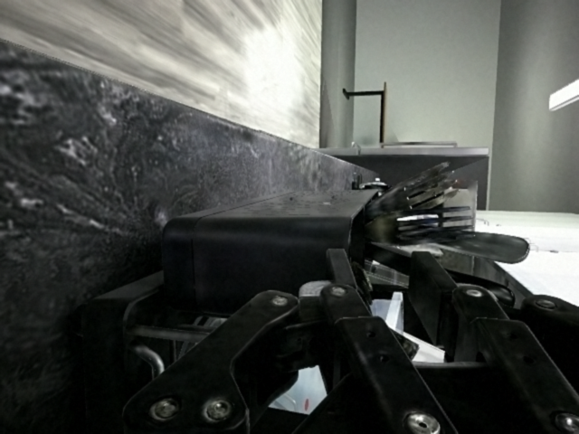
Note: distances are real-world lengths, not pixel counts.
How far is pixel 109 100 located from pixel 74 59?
4.221 ft

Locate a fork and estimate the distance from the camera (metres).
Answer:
(389, 202), 0.286 metres

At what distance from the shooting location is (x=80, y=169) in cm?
23.7

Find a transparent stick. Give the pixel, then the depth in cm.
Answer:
(374, 272), 29.4 cm

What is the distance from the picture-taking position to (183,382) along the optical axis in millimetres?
83

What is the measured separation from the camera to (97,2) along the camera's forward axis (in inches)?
55.21

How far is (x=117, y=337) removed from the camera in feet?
0.694

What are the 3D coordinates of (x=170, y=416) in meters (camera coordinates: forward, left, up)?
(0.074, 0.022, -0.037)

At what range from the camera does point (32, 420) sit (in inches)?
8.36

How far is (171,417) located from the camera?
0.074 metres

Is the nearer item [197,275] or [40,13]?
[197,275]

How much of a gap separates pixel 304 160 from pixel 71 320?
1.953 ft

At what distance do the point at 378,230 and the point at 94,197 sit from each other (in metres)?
0.187

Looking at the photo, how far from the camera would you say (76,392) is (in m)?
0.241

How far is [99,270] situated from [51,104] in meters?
0.103

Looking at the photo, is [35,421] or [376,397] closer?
[376,397]

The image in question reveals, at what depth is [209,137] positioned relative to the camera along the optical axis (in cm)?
39.5

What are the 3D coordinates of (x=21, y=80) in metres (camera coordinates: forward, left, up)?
(0.199, 0.132, 0.068)

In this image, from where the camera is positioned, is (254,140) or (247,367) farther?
(254,140)
